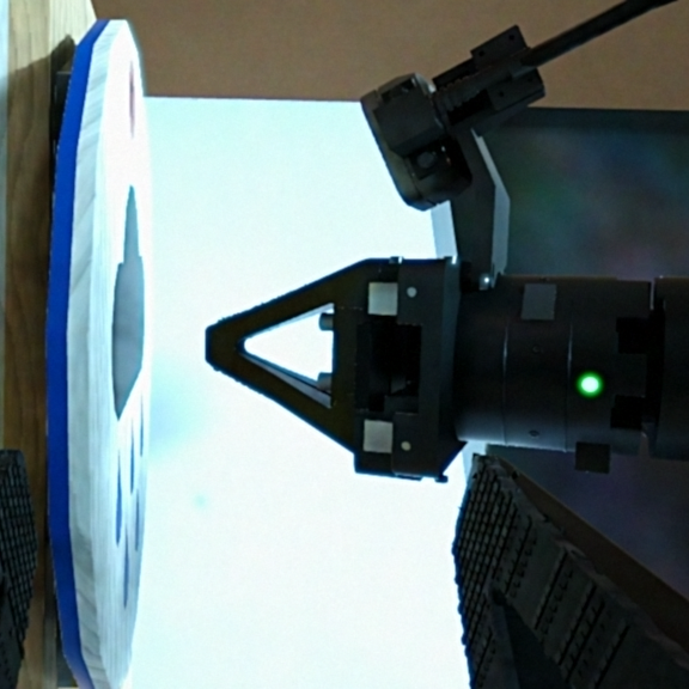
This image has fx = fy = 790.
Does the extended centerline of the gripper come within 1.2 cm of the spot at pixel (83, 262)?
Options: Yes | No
No
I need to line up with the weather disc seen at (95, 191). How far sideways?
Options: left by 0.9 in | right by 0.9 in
left by 0.9 in
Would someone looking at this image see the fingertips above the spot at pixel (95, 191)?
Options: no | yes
no
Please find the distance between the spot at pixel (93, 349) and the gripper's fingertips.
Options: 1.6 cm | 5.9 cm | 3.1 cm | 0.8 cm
3.1 cm
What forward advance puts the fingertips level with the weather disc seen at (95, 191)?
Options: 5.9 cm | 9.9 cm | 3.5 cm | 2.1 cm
3.5 cm
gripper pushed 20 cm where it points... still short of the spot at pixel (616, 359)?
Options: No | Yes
No
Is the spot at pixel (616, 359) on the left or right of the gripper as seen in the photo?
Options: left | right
right
